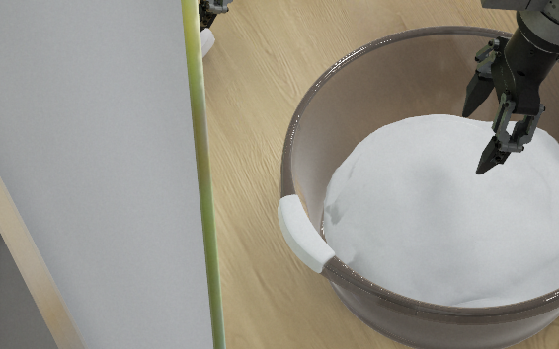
### Tell me the distance between the camera and the point at 161,197. In mm, please.
I'd estimate 1074 millimetres.

### Of the two, the point at 86,272 and the point at 197,290, which is closest to the camera?
The point at 197,290 is closest.

### Which has the larger depth value, the point at 67,214 or the point at 197,327?
The point at 67,214 is the farther one.

### How far back from the lens is the point at 112,153 in mm?
Depth: 1156 millimetres.

### I want to know how far the point at 208,306 is from the point at 197,327. In mm, please.
Roughly 66 millimetres.

